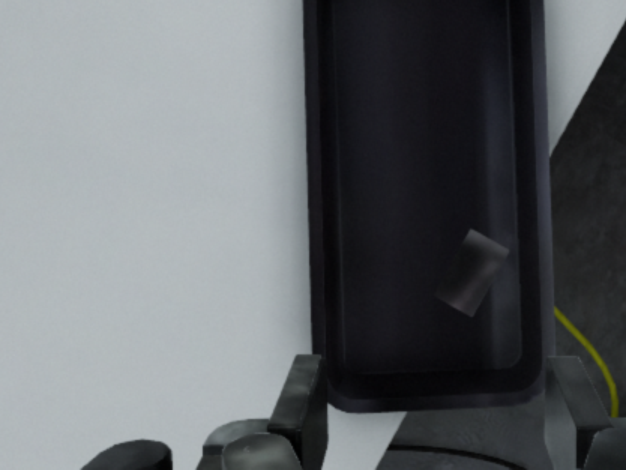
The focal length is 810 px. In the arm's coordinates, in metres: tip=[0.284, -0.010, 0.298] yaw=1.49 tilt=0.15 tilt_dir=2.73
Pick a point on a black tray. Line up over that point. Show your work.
Black tray: pixel (416, 87)
Where the gripper would land: (408, 268)
Error right in the image ≈ 0.004 m
Error up in the image ≈ 0.095 m
Image right, in the arm's axes = (cos(yaw), sin(yaw)) = (cos(1.49), sin(1.49)) = (0.081, 0.997)
Image up, in the arm's axes = (-sin(yaw), cos(yaw)) = (-0.997, 0.081)
Move = error right × image right + error up × image up = 0.004 × (0.081, 0.997) + 0.095 × (-0.997, 0.081) = (-0.094, 0.012) m
Target = tip + move = (0.284, -0.010) + (-0.094, 0.012) = (0.190, 0.002) m
Distance to move = √((-0.094)² + 0.012²) = 0.095 m
Lined up to begin with (within 0.02 m)? 0.095 ≥ 0.02, so no
